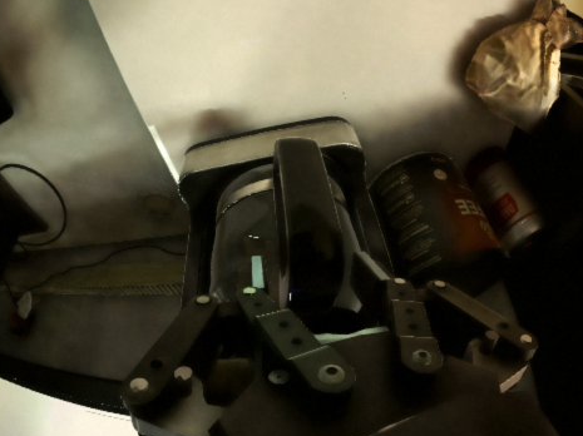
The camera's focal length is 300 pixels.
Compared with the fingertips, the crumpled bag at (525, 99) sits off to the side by 24.8 centimeters to the right.
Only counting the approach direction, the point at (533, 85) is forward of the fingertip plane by 5.3 centimeters.
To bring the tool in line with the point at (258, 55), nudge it left.
